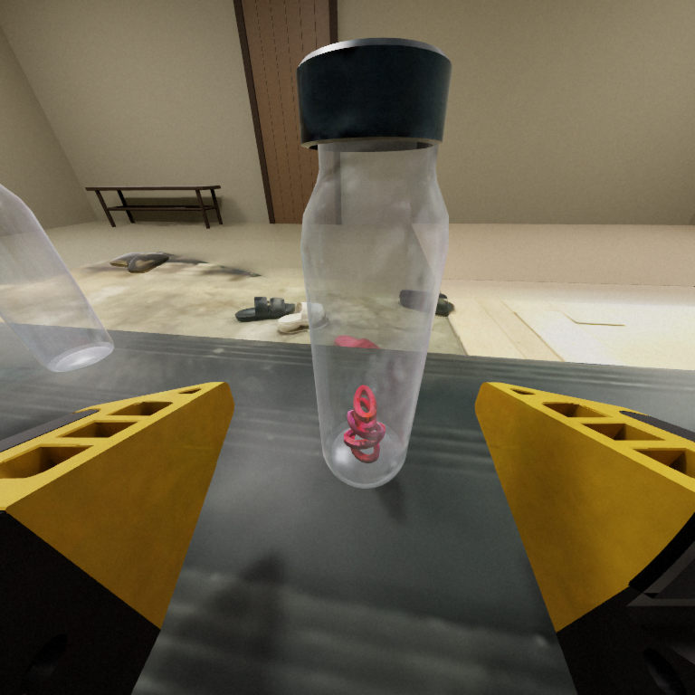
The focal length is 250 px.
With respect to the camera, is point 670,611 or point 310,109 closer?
point 670,611

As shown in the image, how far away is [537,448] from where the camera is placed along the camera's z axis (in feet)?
0.225

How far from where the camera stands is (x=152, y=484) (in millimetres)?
61

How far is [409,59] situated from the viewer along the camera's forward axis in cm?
4.7

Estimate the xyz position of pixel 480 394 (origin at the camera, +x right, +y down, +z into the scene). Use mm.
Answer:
(50, 18, 96)

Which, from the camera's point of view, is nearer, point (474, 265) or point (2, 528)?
point (2, 528)

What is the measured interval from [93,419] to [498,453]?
117mm

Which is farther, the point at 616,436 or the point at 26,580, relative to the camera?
the point at 616,436

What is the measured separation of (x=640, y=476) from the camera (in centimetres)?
4.5

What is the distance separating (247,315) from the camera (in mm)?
1145

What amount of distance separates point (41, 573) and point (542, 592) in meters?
0.109

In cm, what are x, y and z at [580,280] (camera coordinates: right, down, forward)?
(134.4, -38.3, 146.8)

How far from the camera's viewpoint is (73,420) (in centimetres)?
6.2

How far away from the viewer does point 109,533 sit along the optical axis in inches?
2.00

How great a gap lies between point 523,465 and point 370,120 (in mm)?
96

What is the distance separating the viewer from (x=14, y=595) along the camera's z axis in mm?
37

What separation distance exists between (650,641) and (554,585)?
0.022 meters
